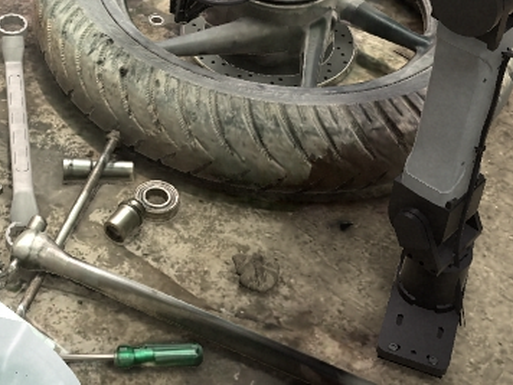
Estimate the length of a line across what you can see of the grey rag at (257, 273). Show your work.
Physical size ≈ 4.5 cm
Endpoints: (236, 273), (279, 273)
Size in the image = 279 - 236 = 43 px
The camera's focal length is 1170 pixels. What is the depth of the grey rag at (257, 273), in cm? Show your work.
Depth = focal length × physical size / size in the image = 1170 × 4.5 / 43 = 122.4 cm
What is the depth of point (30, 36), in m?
1.554
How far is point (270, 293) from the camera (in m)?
1.222
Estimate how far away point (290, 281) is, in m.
1.235
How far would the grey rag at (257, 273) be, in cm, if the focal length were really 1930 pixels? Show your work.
Depth = focal length × physical size / size in the image = 1930 × 4.5 / 43 = 202.0 cm
